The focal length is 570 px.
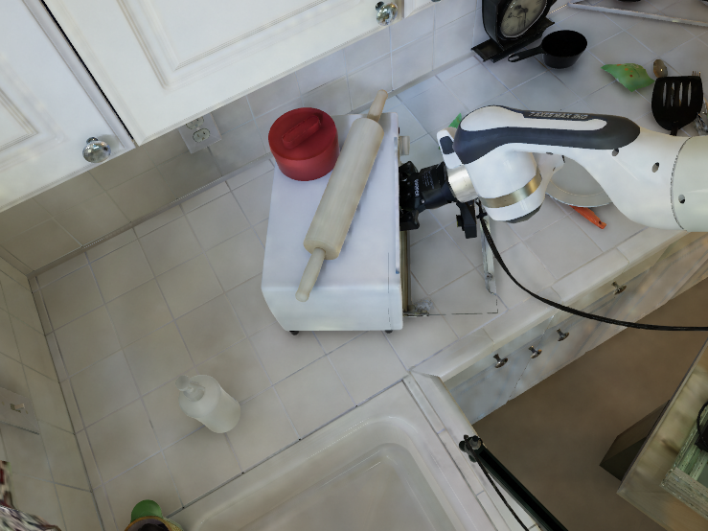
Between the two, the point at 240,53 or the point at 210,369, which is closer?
the point at 240,53

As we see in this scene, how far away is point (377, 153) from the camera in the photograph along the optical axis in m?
1.017

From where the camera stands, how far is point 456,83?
1346 mm

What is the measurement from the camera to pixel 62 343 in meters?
1.125

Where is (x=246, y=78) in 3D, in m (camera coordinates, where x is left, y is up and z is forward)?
(0.133, 0.232, 0.704)

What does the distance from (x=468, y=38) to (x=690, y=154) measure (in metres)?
0.825

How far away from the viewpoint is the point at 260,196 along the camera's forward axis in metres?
1.247

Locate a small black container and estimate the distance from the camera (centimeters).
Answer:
(558, 42), 134.9 centimeters

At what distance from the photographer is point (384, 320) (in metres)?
1.003

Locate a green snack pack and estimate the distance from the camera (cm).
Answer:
[632,75], 127.3 cm

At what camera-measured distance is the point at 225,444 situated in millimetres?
1002

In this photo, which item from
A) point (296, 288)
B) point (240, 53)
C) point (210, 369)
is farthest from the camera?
point (210, 369)

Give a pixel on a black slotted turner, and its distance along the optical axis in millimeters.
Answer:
(669, 116), 1220 millimeters

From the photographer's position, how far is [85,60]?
0.588m

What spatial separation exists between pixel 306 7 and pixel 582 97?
847 mm

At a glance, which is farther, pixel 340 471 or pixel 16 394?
pixel 340 471

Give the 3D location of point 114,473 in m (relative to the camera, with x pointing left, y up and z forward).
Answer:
(0.421, -0.364, 0.997)

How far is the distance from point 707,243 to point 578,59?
0.566m

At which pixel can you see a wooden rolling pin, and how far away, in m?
(349, 172), 0.930 m

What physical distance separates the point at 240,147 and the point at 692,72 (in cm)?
102.7

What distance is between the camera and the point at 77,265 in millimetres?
1208
